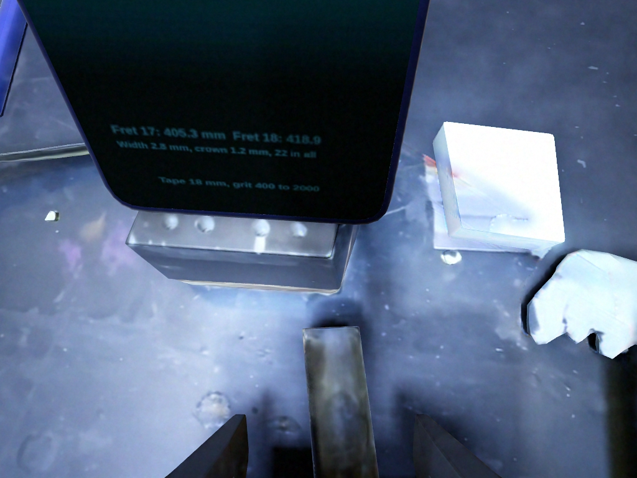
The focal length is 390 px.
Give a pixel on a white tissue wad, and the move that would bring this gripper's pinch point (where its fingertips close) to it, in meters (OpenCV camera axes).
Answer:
(590, 305), offset (0.095, -0.029, 0.036)

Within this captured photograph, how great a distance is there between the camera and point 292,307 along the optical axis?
15.5 centimetres

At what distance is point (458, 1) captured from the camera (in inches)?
7.27

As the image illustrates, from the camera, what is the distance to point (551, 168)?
147mm

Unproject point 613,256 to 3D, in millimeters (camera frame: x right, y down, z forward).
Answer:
(113, 7, 149)

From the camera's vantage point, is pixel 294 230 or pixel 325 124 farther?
pixel 294 230

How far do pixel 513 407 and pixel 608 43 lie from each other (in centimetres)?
16.7

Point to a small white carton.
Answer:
(473, 178)

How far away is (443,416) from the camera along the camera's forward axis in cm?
14.5

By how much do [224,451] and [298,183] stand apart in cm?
6.1

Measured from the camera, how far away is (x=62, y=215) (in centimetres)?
16.6

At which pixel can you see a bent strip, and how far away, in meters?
(46, 152), 0.154 meters

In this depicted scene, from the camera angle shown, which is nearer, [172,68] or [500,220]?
[172,68]

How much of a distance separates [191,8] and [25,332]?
150 millimetres

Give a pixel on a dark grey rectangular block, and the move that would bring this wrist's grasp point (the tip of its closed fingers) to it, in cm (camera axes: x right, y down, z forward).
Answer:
(334, 457), offset (0.1, 0.9, 0.5)

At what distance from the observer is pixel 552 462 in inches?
5.56

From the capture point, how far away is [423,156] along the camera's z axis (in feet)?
0.551

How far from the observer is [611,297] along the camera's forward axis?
0.461ft

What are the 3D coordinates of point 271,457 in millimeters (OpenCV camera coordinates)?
(-17, 81, 144)

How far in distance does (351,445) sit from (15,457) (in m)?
0.130
